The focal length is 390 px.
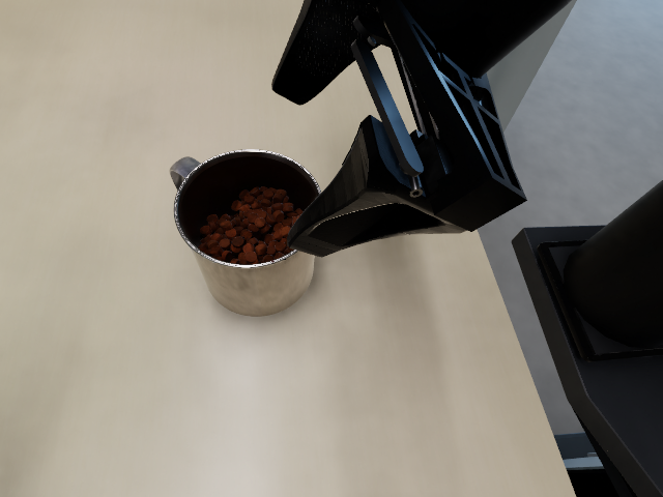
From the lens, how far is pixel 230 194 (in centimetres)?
26.8

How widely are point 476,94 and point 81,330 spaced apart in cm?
26.8

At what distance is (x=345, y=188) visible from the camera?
133 mm

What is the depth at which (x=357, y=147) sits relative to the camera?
125 millimetres

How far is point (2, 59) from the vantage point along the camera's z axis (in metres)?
0.381

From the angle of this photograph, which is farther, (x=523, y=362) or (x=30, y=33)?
(x=30, y=33)

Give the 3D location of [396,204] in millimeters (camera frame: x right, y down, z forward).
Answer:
(25, -17, 152)

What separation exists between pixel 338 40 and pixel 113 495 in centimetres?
27.1

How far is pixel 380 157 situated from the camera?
11.2cm

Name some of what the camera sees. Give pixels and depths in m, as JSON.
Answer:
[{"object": "kibble handful", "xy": [258, 210], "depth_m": 0.260}]

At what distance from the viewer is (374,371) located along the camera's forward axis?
259mm

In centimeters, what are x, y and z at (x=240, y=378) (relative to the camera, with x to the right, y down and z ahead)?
(-5.8, 8.3, 25.0)

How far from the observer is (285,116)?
0.374 m

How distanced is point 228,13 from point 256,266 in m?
0.384

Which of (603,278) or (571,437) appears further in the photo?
(571,437)

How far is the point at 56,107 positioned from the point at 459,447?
428 mm

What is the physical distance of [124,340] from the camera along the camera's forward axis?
10.07 inches

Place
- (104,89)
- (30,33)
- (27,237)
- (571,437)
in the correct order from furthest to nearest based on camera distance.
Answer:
(571,437), (30,33), (104,89), (27,237)
